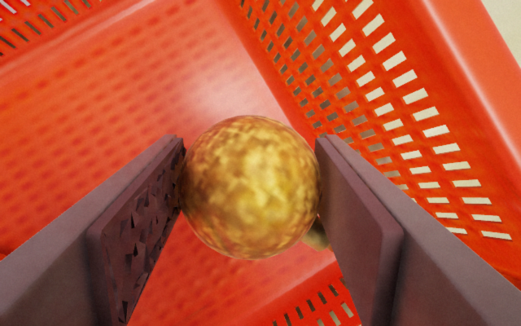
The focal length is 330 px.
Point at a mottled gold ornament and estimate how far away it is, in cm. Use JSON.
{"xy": [262, 171], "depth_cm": 7.1}
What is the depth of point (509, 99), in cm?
9.5
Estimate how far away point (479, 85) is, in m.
0.095
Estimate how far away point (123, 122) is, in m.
0.187
